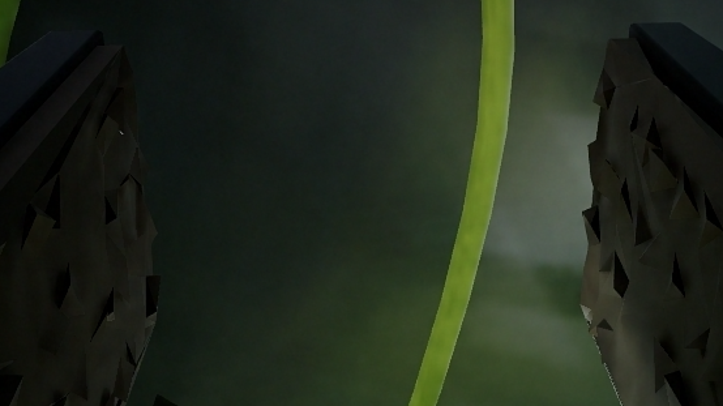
Let me check the distance from the spot at pixel (x=460, y=240) to the spot at pixel (x=339, y=404). Measure in centimetres. No need to be exact.
=> 22
Please identify which of the spot at pixel (x=246, y=9) and the spot at pixel (x=460, y=240) is nearest the camera.
=> spot at pixel (x=460, y=240)
How far is the spot at pixel (x=264, y=321) from me, looking through this camera? Measure in centimetres. No need to be exact.
=> 33
How far do you reckon the spot at pixel (x=521, y=45) is from the spot at pixel (x=246, y=9)? Measure in centimetres. No need to be exact.
=> 8
Which object has the greater depth, the spot at pixel (x=521, y=45) or the spot at pixel (x=339, y=404)?
=> spot at pixel (x=339, y=404)
What's the range from the camera to the spot at pixel (x=295, y=315)? Measure in centimetres. No need to be exact.
=> 33
Please report the distance between the lens and the spot at pixel (x=200, y=394). Measure in centimetres. No need to be exact.
=> 34
